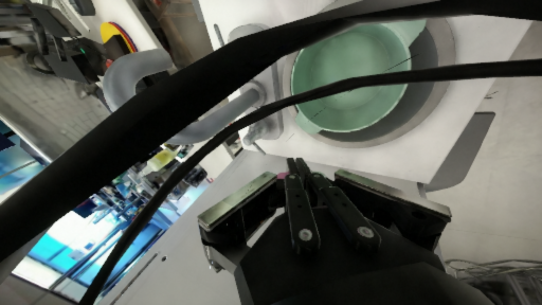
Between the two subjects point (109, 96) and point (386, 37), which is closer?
point (109, 96)

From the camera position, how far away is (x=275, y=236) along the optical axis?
0.077m

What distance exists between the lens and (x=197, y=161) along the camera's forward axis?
7.2 centimetres

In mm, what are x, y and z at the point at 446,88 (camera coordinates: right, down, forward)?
(163, -60, 155)

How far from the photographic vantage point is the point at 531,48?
24.96 inches

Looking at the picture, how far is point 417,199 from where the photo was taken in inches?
3.58

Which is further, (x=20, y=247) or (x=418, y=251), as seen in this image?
(x=418, y=251)

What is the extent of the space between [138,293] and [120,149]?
0.783ft

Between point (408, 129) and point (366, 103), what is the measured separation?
2.29 inches

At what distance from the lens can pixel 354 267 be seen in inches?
2.47

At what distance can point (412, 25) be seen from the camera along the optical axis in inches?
5.42

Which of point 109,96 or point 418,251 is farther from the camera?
point 109,96

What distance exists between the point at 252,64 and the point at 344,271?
7.4 cm

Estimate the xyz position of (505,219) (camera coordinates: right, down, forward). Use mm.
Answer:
(1443, 414, 1025)

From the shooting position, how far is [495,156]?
2.848 feet

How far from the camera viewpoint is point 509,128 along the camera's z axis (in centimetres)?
78.6

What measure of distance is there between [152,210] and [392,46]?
0.241m
